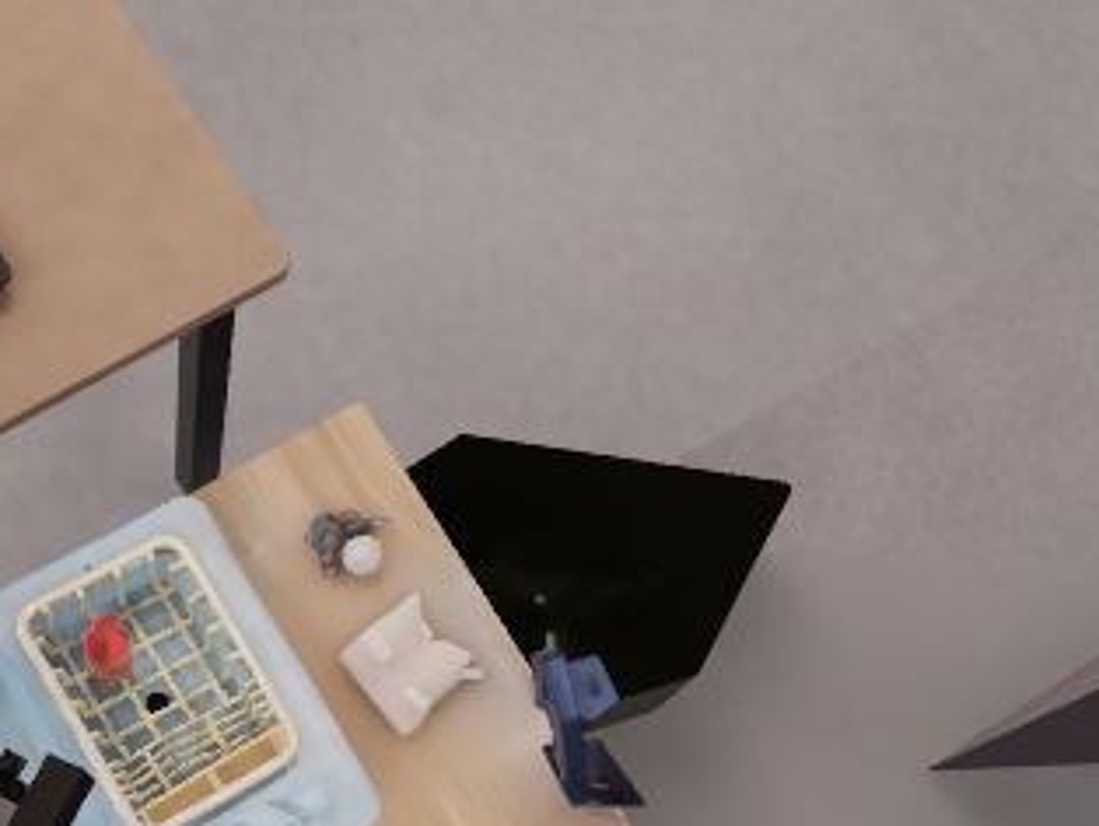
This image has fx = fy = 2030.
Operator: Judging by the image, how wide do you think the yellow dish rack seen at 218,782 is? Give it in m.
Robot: 0.13 m
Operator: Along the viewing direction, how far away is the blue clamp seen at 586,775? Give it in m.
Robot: 1.53 m
